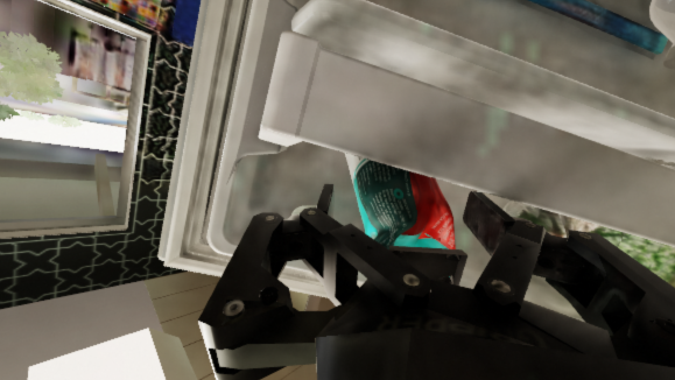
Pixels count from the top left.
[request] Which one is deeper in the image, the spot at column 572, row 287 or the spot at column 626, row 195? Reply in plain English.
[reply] Of the spot at column 626, row 195 and the spot at column 572, row 287, the one farther from the camera is the spot at column 626, row 195.
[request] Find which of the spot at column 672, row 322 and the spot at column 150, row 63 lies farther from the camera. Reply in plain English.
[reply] Of the spot at column 672, row 322 and the spot at column 150, row 63, the one with the larger depth is the spot at column 150, row 63.
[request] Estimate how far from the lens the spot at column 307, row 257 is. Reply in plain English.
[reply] The spot at column 307, row 257 appears at a camera distance of 11.7 cm.
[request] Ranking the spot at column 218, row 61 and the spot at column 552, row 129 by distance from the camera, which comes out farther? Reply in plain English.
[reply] In this photo, of the spot at column 218, row 61 and the spot at column 552, row 129, the more distant one is the spot at column 218, row 61.
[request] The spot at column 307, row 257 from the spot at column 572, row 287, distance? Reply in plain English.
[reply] The segment joining the spot at column 307, row 257 and the spot at column 572, row 287 has a length of 11.8 cm.
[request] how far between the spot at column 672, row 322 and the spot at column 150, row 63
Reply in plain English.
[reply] A string stretched from the spot at column 672, row 322 to the spot at column 150, row 63 would measure 143.9 cm.
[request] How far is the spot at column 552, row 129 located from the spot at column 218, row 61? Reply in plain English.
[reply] Measured point to point, the spot at column 552, row 129 and the spot at column 218, row 61 are 24.2 cm apart.
